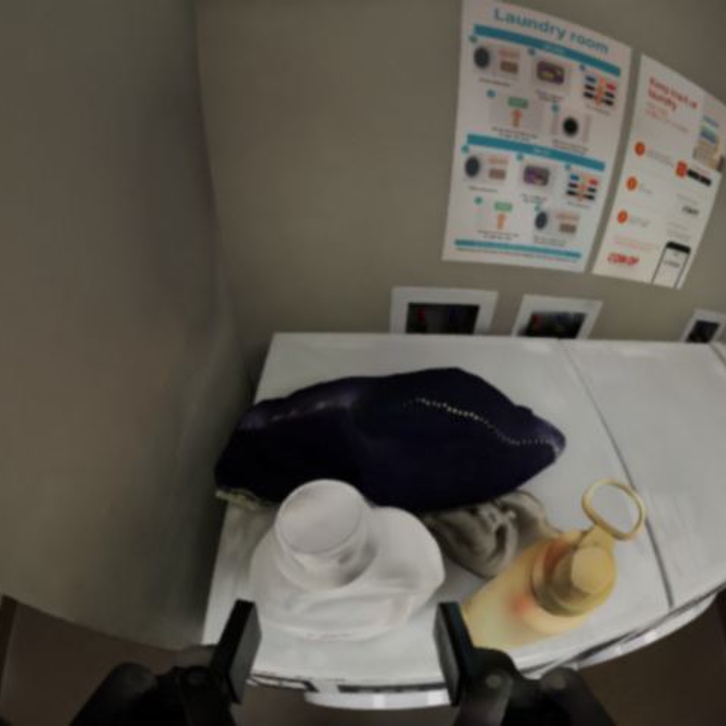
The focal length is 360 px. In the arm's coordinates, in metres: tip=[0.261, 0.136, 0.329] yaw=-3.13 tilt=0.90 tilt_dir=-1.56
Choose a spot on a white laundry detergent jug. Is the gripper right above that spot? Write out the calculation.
White laundry detergent jug: pixel (294, 595)
Spot straight below the gripper: (351, 644)
Gap right in the image ≈ -0.038 m
Gap up in the image ≈ 0.024 m
Image right, in the arm's axes = (cos(yaw), sin(yaw)) = (cos(-3.13), sin(-3.13)) = (-1.000, -0.012)
Image up, in the arm's axes = (-sin(yaw), cos(yaw)) = (0.012, -1.000)
Move = gap right · image right + gap up · image up = -0.038 · (-1.000, -0.012) + 0.024 · (0.012, -1.000) = (0.038, -0.024) m
New position = tip + move = (0.261, 0.136) + (0.038, -0.024) = (0.299, 0.112) m
Distance to move = √(0.038² + (-0.024)²) = 0.045 m
Lined up (within 0.02 m)? 0.045 ≥ 0.02, so no
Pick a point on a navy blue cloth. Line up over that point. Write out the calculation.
Navy blue cloth: pixel (456, 418)
Spot straight below the gripper: (351, 644)
Gap right in the image ≈ 0.132 m
Gap up in the image ≈ 0.252 m
Image right, in the arm's axes = (cos(yaw), sin(yaw)) = (cos(-3.13), sin(-3.13)) = (-1.000, -0.012)
Image up, in the arm's axes = (-sin(yaw), cos(yaw)) = (0.012, -1.000)
Move = gap right · image right + gap up · image up = 0.132 · (-1.000, -0.012) + 0.252 · (0.012, -1.000) = (-0.129, -0.254) m
New position = tip + move = (0.261, 0.136) + (-0.129, -0.254) = (0.132, -0.118) m
Distance to move = √((-0.129)² + (-0.254)²) = 0.285 m
Already lined up (within 0.02 m)? 0.285 ≥ 0.02, so no
